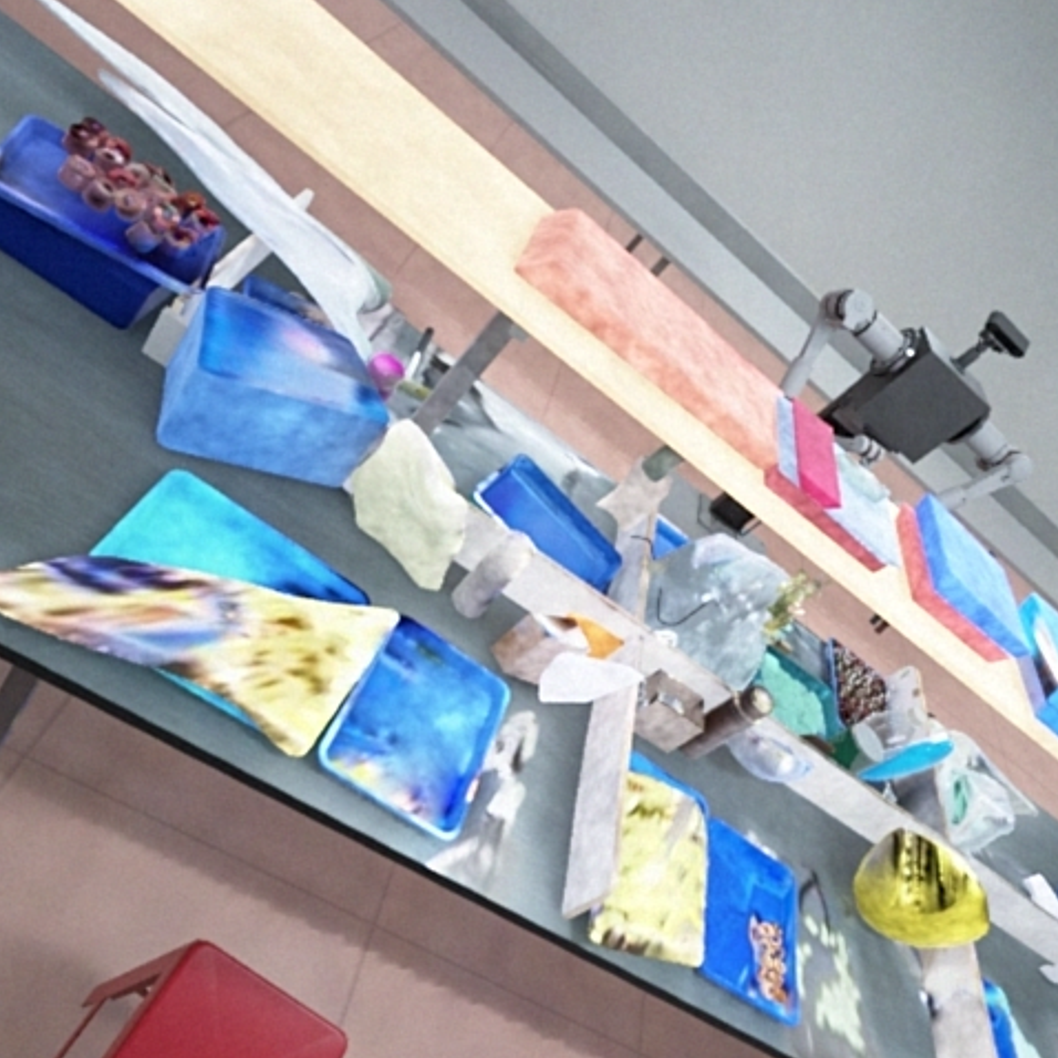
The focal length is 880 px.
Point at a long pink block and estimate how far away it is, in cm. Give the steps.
Position in the image: (609, 308)
Edge pixels: (533, 230), (776, 427)
Apparent size = sqrt((776 - 533)**2 + (427 - 230)**2) = 313 px
True size ~ 48.5 cm
Depth = focal length * true size / apparent size = 880 * 48.5 / 313 = 136.4 cm
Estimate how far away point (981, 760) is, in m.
2.440
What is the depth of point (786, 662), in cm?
227.2
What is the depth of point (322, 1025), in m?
1.343
